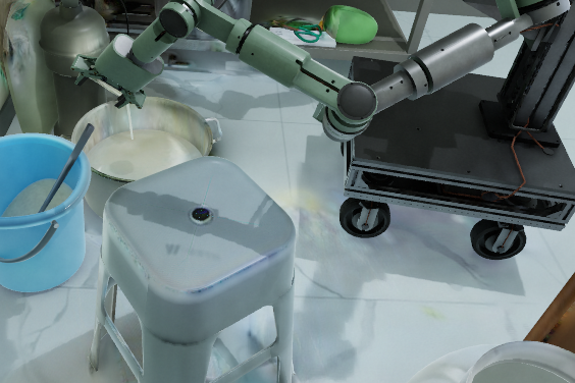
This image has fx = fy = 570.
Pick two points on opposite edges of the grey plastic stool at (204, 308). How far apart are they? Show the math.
Real size ≈ 40.4 cm
Endpoints: (95, 307), (293, 309)
Apparent size = sqrt((293 - 95)^2 + (309 - 307)^2) = 198 px
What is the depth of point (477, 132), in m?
1.559
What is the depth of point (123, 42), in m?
0.982
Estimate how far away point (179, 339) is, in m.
0.962
